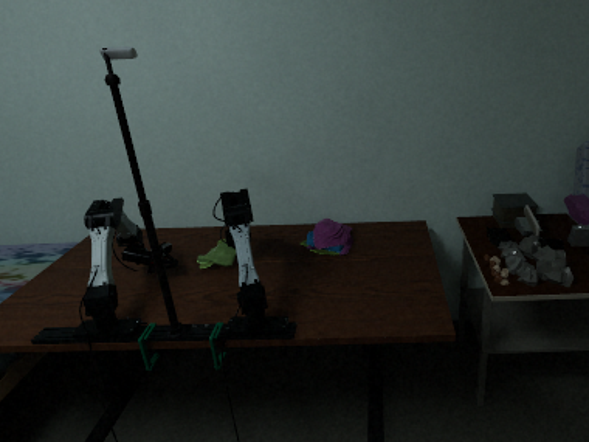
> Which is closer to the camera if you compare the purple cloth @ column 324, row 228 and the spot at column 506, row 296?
The spot at column 506, row 296.
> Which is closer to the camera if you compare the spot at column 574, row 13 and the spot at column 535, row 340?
The spot at column 574, row 13.
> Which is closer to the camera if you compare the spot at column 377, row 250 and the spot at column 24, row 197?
The spot at column 377, row 250.
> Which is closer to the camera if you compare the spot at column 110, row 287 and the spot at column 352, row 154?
The spot at column 110, row 287.
